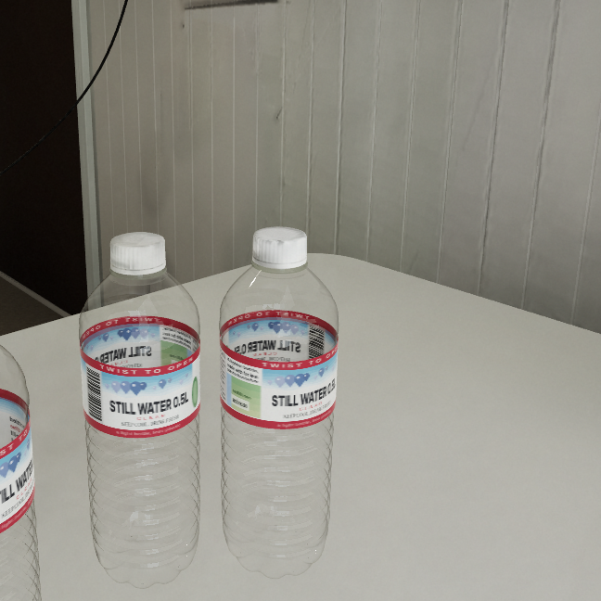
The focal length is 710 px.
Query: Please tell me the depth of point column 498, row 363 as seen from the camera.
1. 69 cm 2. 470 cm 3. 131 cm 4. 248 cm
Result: 1
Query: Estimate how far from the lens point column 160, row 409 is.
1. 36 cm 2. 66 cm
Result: 1
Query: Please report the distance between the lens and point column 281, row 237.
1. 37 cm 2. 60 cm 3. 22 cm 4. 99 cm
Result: 1
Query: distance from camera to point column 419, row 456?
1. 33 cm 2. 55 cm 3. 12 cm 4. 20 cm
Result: 2
